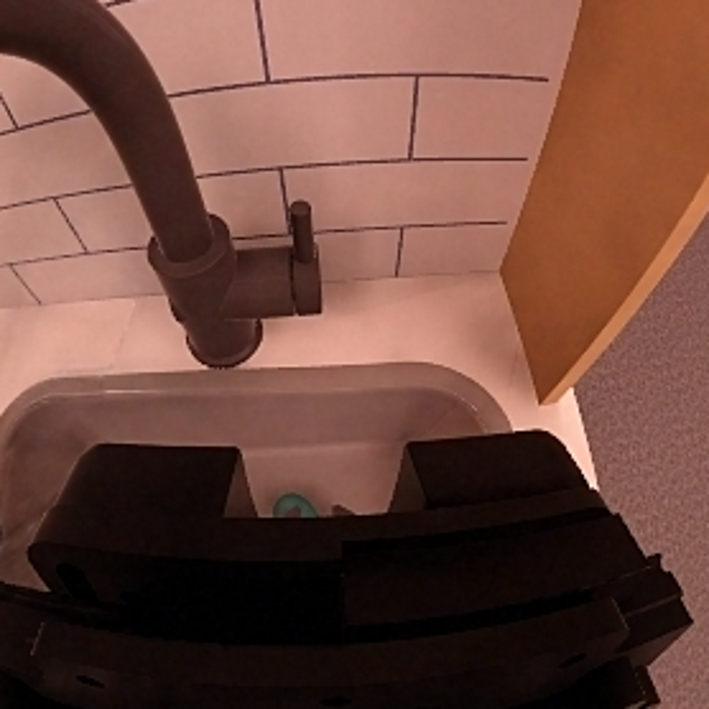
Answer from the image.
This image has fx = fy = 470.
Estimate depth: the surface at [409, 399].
about 0.210 m

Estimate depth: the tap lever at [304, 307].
about 0.176 m

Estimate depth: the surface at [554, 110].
about 0.149 m

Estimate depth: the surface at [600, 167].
about 0.129 m

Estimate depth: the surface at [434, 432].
about 0.229 m

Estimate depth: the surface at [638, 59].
about 0.095 m

